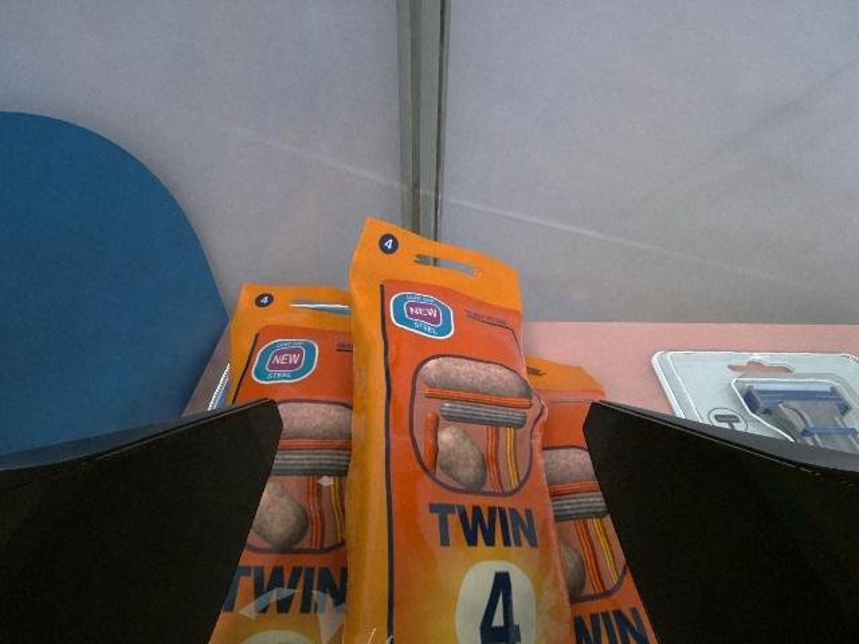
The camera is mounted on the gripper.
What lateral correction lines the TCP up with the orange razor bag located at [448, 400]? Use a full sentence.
I need to move sideways to line up with the orange razor bag located at [448, 400], and the move is 5mm right.
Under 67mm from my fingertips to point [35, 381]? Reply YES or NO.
NO
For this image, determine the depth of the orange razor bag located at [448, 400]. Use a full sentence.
The orange razor bag located at [448, 400] sits 141mm from the camera.
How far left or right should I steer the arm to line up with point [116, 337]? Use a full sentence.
In the left-right direction, point [116, 337] is displaced from the claw by 111mm left.
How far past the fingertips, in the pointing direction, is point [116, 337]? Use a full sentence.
Projected onto the approach axis, the distance from the fingertips to point [116, 337] comes to 44mm.
